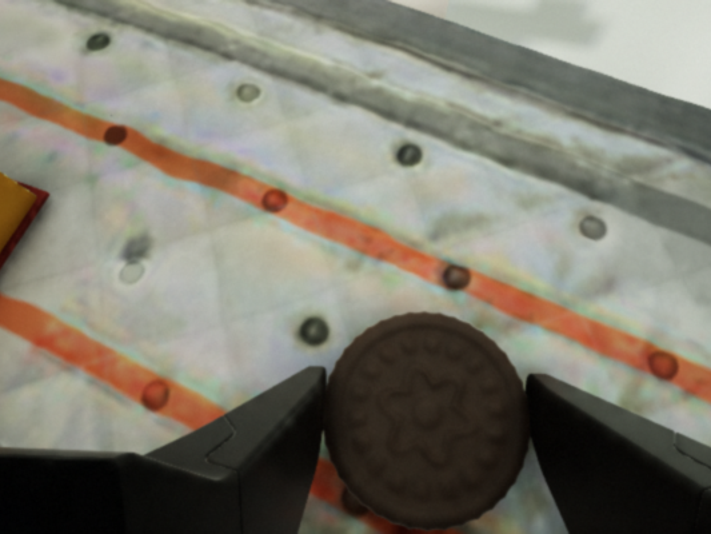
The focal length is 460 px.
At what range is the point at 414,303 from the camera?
13.8cm

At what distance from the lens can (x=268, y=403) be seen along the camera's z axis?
3.18 inches

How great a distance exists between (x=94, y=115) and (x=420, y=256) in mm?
129

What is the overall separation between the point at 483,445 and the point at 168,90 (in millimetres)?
160

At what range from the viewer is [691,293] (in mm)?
137

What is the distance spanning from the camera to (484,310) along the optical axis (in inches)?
5.40

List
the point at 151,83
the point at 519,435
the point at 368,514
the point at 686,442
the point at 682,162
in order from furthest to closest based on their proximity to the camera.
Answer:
the point at 151,83
the point at 682,162
the point at 368,514
the point at 519,435
the point at 686,442

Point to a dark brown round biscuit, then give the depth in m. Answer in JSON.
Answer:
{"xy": [394, 447], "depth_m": 0.100}

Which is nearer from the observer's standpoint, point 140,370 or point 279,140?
point 140,370

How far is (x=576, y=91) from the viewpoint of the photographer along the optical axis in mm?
161

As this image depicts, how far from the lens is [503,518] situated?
0.119m

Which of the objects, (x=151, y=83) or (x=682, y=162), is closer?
(x=682, y=162)

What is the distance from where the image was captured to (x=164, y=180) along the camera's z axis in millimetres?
157

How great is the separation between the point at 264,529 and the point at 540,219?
4.78 inches

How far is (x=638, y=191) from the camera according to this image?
0.149 meters

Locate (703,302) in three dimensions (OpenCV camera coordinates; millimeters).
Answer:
(106, 11, 136)

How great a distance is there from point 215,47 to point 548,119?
12.7 centimetres

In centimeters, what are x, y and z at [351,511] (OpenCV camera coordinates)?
(-0.1, 6.5, 12.1)
